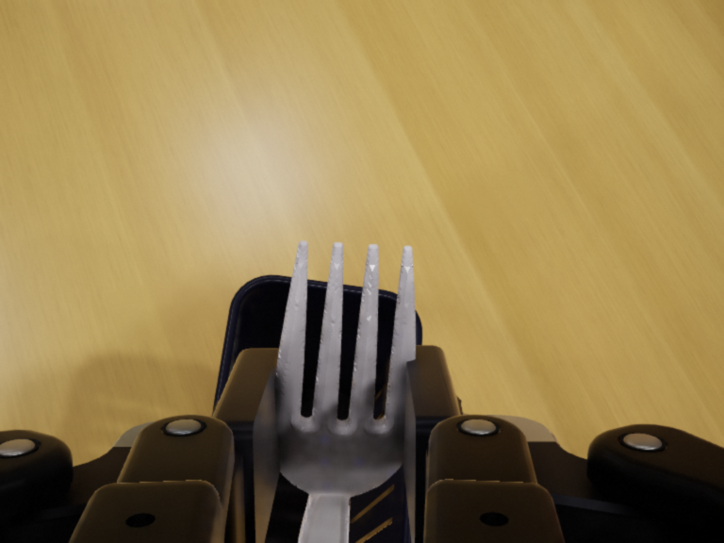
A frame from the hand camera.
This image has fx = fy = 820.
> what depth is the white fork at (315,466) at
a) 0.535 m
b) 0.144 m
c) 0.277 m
b)
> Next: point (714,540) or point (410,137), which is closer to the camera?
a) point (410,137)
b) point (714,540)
b)
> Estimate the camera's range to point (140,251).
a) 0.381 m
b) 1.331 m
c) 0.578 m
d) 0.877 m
a)
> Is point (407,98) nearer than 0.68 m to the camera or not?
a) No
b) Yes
b)
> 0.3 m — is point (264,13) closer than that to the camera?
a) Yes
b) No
b)
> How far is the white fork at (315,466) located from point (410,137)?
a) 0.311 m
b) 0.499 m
a)
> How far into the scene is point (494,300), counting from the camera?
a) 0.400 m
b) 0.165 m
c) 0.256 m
a)
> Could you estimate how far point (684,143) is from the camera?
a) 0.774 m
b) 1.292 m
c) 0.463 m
c)
